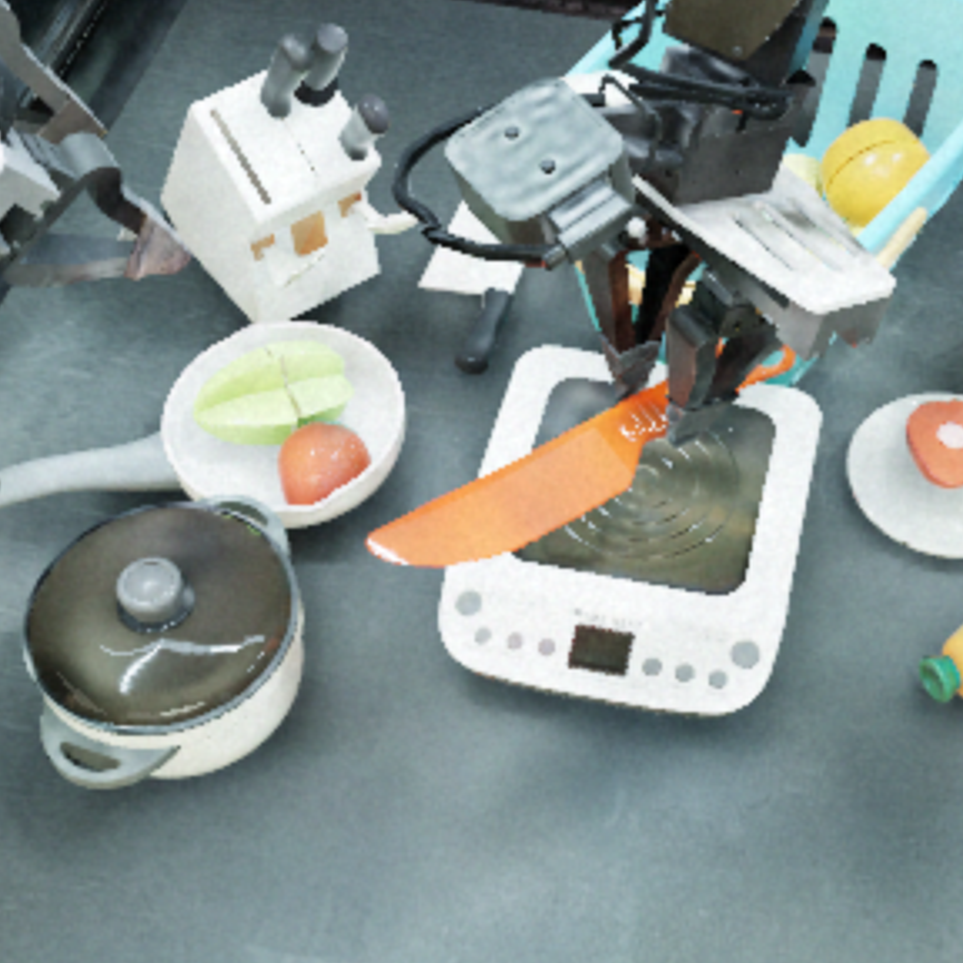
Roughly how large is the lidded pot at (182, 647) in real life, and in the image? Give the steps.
True size ≈ 11.4 cm
Edge pixels: (24, 618), (297, 618)
Size in the image = 297 − 24 = 273 px
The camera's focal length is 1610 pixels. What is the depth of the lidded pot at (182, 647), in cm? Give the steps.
Distance from the camera = focal length × true size / size in the image = 1610 × 11.4 / 273 = 67.2 cm
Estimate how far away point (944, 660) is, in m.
0.714
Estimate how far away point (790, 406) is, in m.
0.786
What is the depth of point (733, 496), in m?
0.754
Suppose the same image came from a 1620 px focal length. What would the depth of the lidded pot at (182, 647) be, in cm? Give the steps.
Distance from the camera = focal length × true size / size in the image = 1620 × 11.4 / 273 = 67.6 cm
